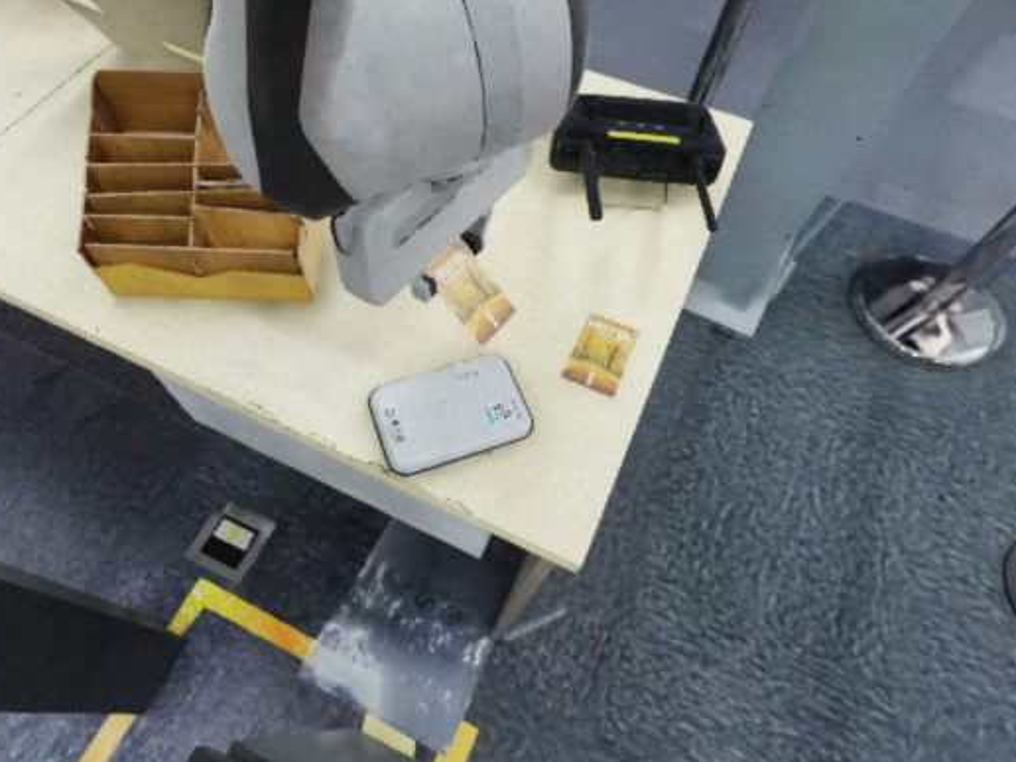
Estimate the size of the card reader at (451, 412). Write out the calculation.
True span ≈ 13.1 cm
Endpoints: (378, 436), (519, 391)
Apparent span = √((519 − 378)² + (436 − 391)²) = 148 px
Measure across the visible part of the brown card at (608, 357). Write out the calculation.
True span ≈ 5.4 cm
Endpoints: (575, 344), (627, 365)
Apparent span = √((627 − 575)² + (365 − 344)²) = 56 px
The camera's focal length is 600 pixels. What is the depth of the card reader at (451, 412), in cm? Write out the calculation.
Distance from the camera = focal length × true span ÷ apparent span = 600 × 13.1 ÷ 148 = 53.1 cm
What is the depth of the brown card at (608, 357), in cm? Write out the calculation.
Distance from the camera = focal length × true span ÷ apparent span = 600 × 5.4 ÷ 56 = 57.9 cm
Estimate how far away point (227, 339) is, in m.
0.578
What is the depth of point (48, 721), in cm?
107.4
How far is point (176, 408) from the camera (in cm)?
136.3
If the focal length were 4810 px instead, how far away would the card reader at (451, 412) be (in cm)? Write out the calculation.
Distance from the camera = focal length × true span ÷ apparent span = 4810 × 13.1 ÷ 148 = 425.8 cm
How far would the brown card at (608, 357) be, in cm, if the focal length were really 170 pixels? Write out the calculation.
Distance from the camera = focal length × true span ÷ apparent span = 170 × 5.4 ÷ 56 = 16.4 cm
